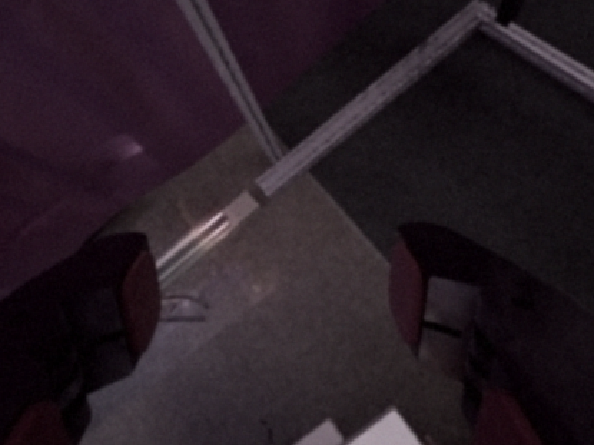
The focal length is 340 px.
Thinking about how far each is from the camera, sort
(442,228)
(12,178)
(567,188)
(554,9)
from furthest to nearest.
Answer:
(554,9)
(567,188)
(12,178)
(442,228)

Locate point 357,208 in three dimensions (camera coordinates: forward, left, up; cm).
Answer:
(99.6, -17.1, 4.4)

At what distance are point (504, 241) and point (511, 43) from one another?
612 millimetres

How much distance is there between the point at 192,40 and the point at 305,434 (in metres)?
1.013

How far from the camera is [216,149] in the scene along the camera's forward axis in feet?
3.794

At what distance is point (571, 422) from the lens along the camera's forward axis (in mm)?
55

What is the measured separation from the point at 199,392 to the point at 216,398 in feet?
0.175

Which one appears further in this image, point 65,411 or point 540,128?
point 540,128

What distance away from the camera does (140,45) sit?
2.457 feet

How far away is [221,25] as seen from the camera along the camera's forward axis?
0.846 meters

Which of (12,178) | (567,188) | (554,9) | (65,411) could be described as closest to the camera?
(65,411)

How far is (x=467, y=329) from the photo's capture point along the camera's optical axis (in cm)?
9.9

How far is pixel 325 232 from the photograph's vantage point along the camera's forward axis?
3.255ft

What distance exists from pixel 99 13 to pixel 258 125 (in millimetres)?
424

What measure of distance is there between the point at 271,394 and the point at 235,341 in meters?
0.167

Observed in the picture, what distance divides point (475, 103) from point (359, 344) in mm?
768

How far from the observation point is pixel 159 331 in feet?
3.283

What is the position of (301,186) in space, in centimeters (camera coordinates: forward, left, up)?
(105.1, -0.9, 11.3)

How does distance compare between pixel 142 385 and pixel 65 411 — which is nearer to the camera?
pixel 65 411

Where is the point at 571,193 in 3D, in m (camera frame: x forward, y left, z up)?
(0.898, -0.692, 0.075)

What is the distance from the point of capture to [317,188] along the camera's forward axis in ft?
3.409

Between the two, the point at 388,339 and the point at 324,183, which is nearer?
the point at 388,339

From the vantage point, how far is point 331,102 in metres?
1.121
